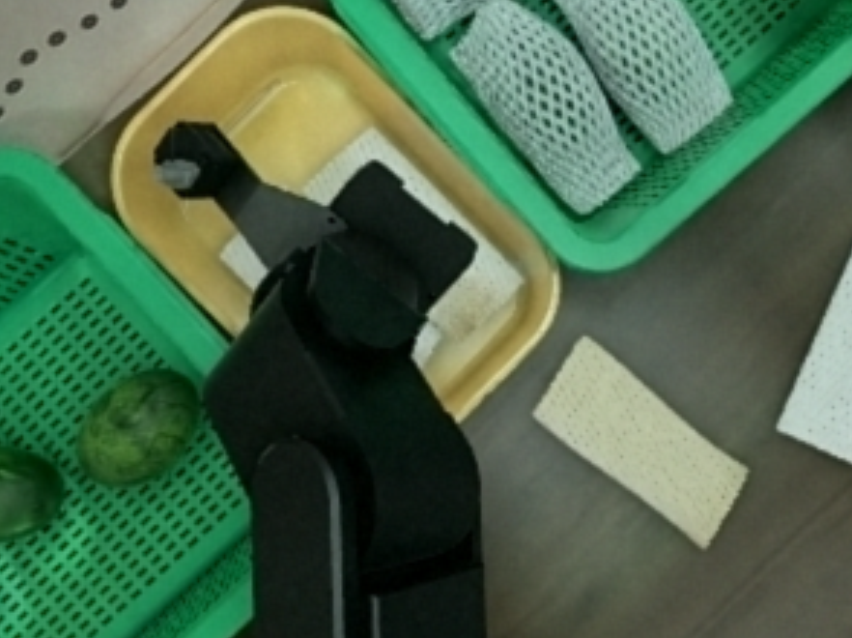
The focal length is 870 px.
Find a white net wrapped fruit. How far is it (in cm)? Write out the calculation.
Pixel: (639, 62)
Edges: (591, 59), (679, 0)
Apparent span = √((679 − 591)² + (59 − 0)²) = 106 px
Actual span ≈ 5.9 cm
Depth = focal length × actual span ÷ apparent span = 870 × 5.9 ÷ 106 = 48.4 cm
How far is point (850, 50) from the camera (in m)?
0.454
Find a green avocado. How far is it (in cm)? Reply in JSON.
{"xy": [10, 511], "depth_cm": 49.1}
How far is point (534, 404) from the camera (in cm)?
55.5
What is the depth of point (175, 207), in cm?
54.1
